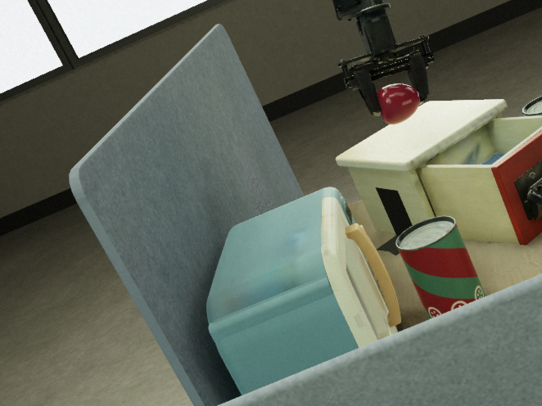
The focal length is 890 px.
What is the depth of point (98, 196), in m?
0.59
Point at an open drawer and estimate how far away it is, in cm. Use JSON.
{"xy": [538, 146], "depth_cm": 87.0}
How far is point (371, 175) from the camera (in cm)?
100.3
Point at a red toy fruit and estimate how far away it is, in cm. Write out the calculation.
Position in the image: (399, 96)
Endpoints: (380, 106), (419, 99)
Size in pixels = sqrt((419 - 380)^2 + (106 - 99)^2) = 40 px
Actual size ≈ 4.3 cm
Distance from the camera = focal length * actual size / size in pixels = 890 * 4.3 / 40 = 95.7 cm
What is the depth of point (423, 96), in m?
0.95
